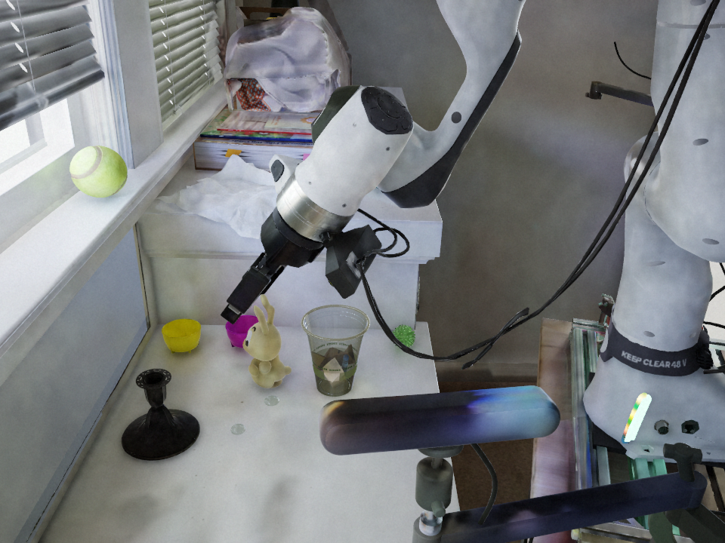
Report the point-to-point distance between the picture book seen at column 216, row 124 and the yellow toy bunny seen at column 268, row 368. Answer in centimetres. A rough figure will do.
55 centimetres or so.
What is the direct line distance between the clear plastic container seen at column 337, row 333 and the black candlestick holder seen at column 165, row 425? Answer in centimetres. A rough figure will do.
I'd say 27 centimetres.
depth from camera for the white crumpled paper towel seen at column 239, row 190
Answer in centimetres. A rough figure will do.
About 109 centimetres from the camera.
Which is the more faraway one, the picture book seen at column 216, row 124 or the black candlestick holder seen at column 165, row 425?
It's the picture book.
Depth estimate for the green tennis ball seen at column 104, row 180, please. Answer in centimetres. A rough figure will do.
Maybe 80 centimetres.
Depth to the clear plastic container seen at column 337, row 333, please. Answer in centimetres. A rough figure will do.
The depth is 96 centimetres.
